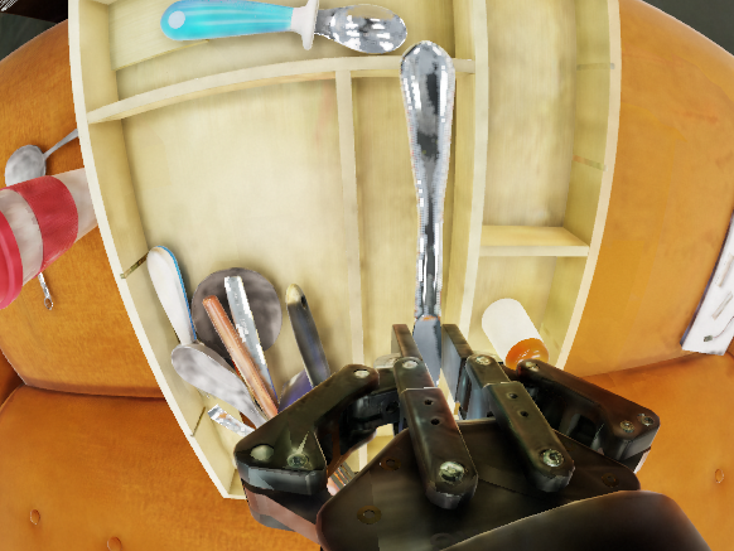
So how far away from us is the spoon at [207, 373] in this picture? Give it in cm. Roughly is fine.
Along the camera's viewing axis, the spoon at [207, 373] is 24 centimeters out.
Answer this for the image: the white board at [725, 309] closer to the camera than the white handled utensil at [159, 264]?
No
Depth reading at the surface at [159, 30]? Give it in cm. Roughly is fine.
The camera sees the surface at [159, 30] at a depth of 15 centimeters.
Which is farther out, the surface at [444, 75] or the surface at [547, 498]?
Out of the surface at [444, 75] and the surface at [547, 498], the one further from the camera is the surface at [444, 75].
